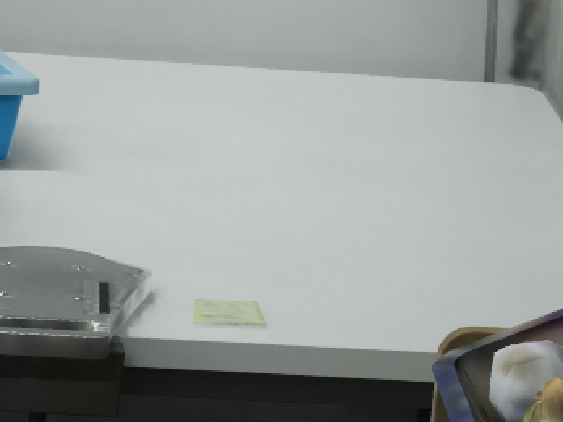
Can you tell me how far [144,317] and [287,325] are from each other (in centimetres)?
12.8

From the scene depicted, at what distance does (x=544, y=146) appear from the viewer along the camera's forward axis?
10.809 ft

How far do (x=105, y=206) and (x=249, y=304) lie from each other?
1.189ft

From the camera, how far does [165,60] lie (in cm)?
360.6

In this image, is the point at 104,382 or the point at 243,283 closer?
the point at 104,382

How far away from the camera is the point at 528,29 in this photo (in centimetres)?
362.2

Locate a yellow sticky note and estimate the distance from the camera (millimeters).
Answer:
(245, 314), 2520 millimeters

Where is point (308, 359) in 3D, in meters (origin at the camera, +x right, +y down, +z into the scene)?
(0.024, 0.132, 2.454)

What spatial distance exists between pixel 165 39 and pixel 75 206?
0.774 meters

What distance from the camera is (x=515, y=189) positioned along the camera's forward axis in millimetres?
3071

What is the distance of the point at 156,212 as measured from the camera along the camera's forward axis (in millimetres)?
2858

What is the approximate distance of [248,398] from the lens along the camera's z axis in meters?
2.536

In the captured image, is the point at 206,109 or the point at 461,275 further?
the point at 206,109

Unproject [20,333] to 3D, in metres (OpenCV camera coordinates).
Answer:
(-0.221, 0.104, 2.356)

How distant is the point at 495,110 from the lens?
3.469m

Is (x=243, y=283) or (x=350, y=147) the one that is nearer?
(x=243, y=283)

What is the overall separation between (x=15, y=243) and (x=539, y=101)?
3.421 feet

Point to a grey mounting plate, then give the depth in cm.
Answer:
(34, 311), 242.1 cm

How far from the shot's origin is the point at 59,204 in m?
2.859
